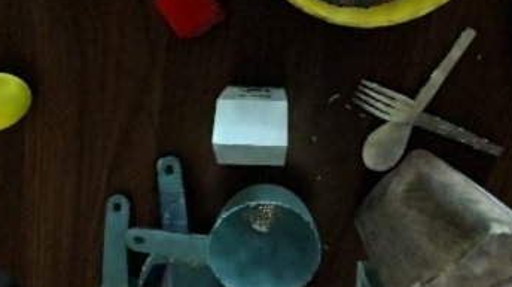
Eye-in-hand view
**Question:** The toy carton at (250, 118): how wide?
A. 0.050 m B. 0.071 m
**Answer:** A. 0.050 m

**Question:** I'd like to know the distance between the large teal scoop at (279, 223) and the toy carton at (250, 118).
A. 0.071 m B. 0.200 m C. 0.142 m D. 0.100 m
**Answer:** C. 0.142 m

